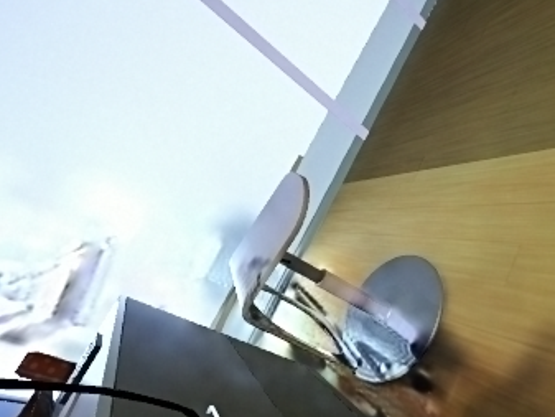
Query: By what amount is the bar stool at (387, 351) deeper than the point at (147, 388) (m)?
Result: The difference in camera distance, the bar stool at (387, 351) minus the point at (147, 388), is 0.466 metres.
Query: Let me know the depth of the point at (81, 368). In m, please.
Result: Measured from the camera, the point at (81, 368) is 0.870 metres away.
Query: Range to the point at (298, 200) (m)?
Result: The z-distance from the camera to the point at (298, 200) is 0.945 metres.
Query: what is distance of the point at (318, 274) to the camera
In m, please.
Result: The point at (318, 274) appears at a camera distance of 1.129 metres.
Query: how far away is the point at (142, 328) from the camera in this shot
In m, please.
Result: The camera sees the point at (142, 328) at a depth of 0.983 metres.
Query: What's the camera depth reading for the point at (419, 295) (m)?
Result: From the look of it, the point at (419, 295) is 1.129 metres from the camera.
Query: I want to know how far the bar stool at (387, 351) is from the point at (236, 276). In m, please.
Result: The point at (236, 276) lies at a distance from the bar stool at (387, 351) of about 0.562 metres.
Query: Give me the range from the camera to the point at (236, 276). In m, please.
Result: The point at (236, 276) sits 1.082 metres from the camera.
